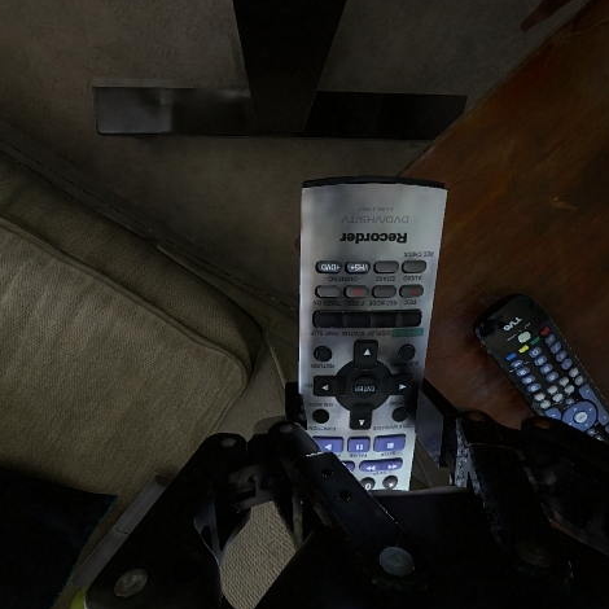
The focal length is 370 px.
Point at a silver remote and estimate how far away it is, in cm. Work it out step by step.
Pixel: (349, 395)
Edge pixels: (299, 331), (428, 332)
Span in pixels = √((428 − 299)² + (332 − 331)²) = 129 px
Real span ≈ 5.0 cm
Distance = focal length × real span / span in pixels = 370 × 5.0 / 129 = 14.3 cm
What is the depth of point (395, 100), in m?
0.647
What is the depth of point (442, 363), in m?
0.300
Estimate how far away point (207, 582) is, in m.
0.069
